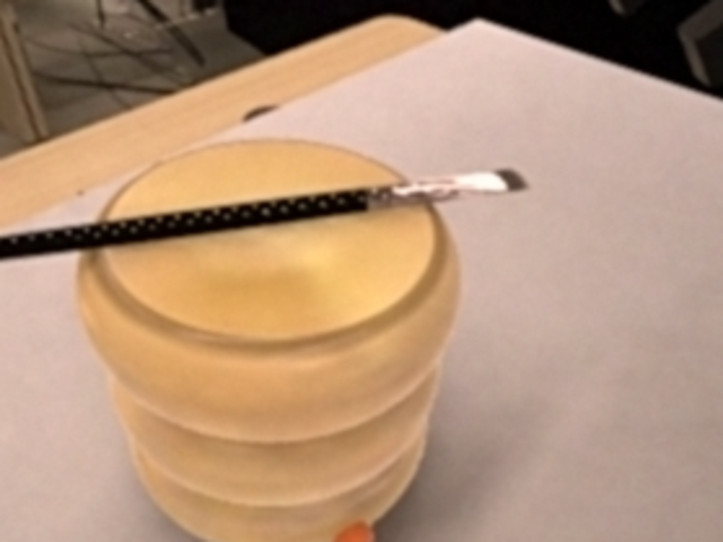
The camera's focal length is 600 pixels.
<question>From this vantage point, how far off is the black makeup brush near column 286, row 213 in millimeters?</question>
<answer>157 mm.</answer>
<question>What is the depth value of the spot at pixel column 351, row 374 in millimeters?</question>
<answer>131 mm.</answer>
<question>camera to the cream ribbed cup near column 275, row 403 longer than camera to the spot at pixel column 288, row 478? (Y/N)</question>
<answer>N.</answer>
<question>What's the camera's distance to the spot at pixel column 268, row 478 in millimeters?</question>
<answer>149 mm.</answer>
<question>What's the camera depth reading for the spot at pixel column 263, row 424 in millimeters?</question>
<answer>131 mm.</answer>
<question>What's the as-the-crow-flies distance from the cream ribbed cup near column 275, row 403 to the black makeup brush near column 286, row 213 in millimeters?</question>
<answer>52 mm.</answer>
